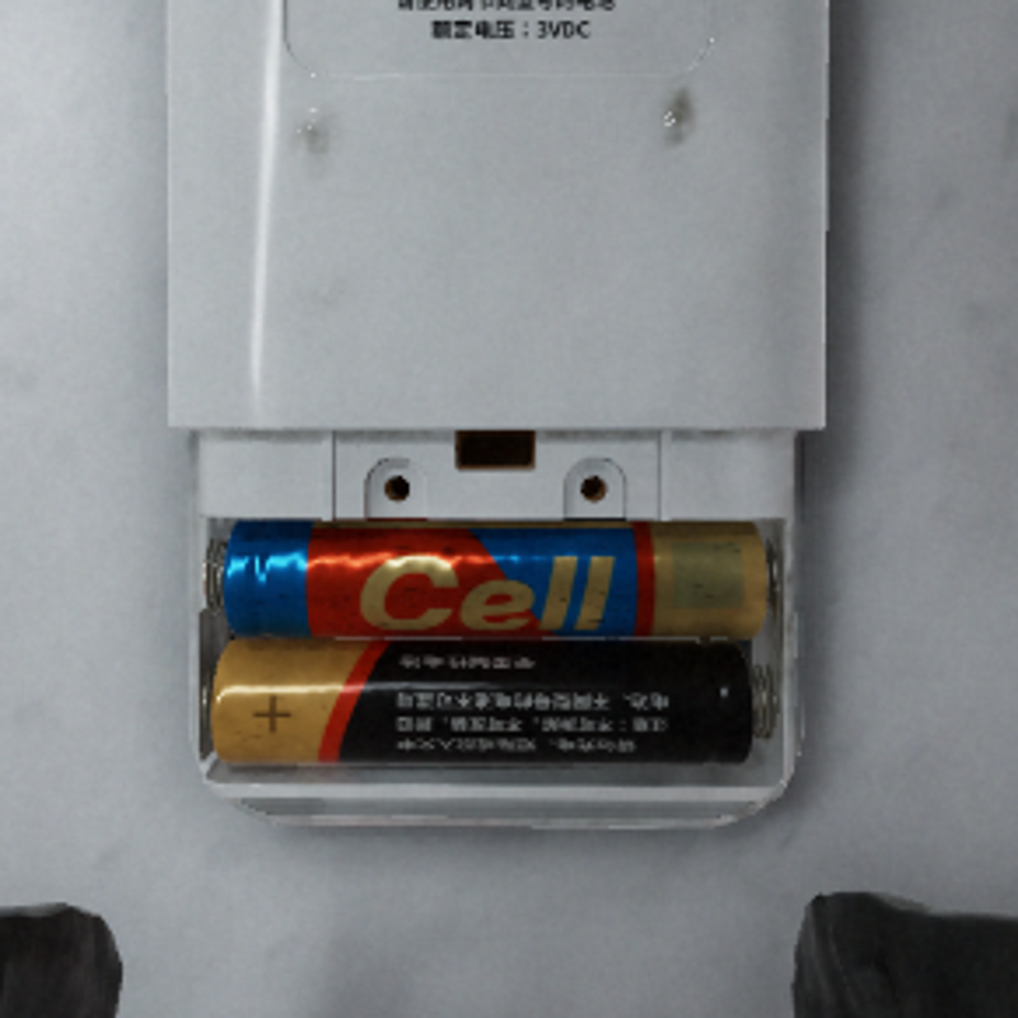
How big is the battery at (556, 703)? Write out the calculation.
True size ≈ 4.3 cm
Edge pixels: (209, 703), (752, 703)
Size in the image = 752 − 209 = 543 px
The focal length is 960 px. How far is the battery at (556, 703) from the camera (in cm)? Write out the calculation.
Distance from the camera = focal length × true size / size in the image = 960 × 4.3 / 543 = 7.6 cm
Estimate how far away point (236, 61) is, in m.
0.07
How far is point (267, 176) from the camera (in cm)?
7.2
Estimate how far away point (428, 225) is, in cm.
7.2
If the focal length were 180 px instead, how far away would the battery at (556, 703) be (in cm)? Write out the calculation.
Distance from the camera = focal length × true size / size in the image = 180 × 4.3 / 543 = 1.4 cm
